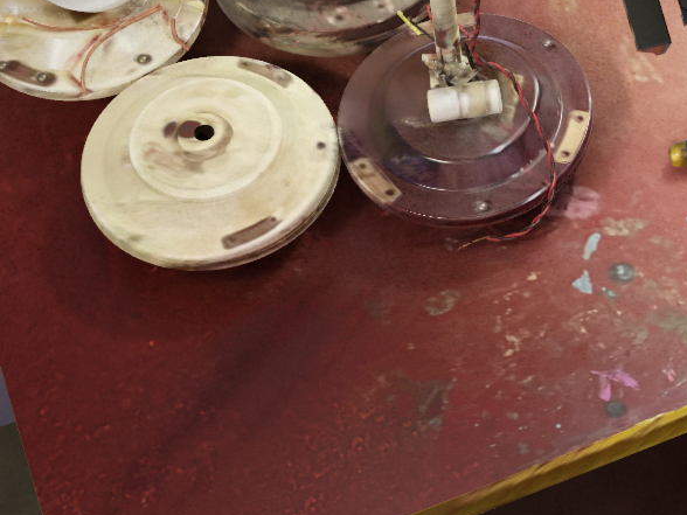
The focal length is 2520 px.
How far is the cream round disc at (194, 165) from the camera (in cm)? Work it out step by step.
Physical span ≈ 20.6 cm
Edge pixels: (81, 184), (338, 142)
Span in the image = √((338 - 81)² + (184 - 142)²) = 260 px
Depth = focal length × physical span / span in the image = 2520 × 20.6 / 260 = 199.7 cm
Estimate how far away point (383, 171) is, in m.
2.006
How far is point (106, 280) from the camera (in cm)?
201.7
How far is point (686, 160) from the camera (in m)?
2.043
